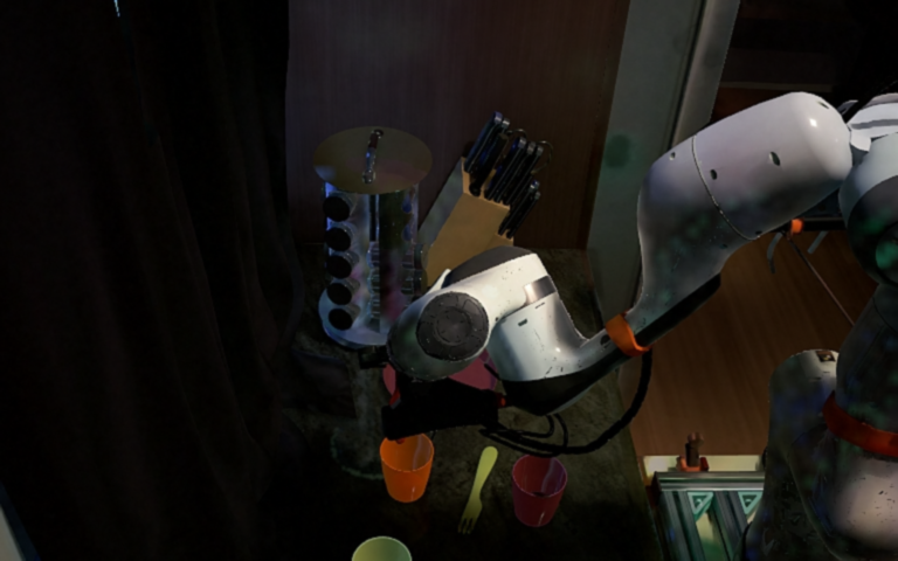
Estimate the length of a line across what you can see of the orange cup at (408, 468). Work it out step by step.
True size ≈ 6.7 cm
Opposite edges: (383, 472), (431, 466)
Apparent size = √((431 − 383)² + (472 − 466)²) = 48 px
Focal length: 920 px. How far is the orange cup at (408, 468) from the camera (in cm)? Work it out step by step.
Depth = focal length × true size / apparent size = 920 × 6.7 / 48 = 128.4 cm
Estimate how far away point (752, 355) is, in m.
2.911
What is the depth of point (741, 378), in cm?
283.4
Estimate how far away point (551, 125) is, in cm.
162.1
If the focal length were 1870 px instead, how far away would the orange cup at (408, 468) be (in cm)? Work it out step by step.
Depth = focal length × true size / apparent size = 1870 × 6.7 / 48 = 261.0 cm
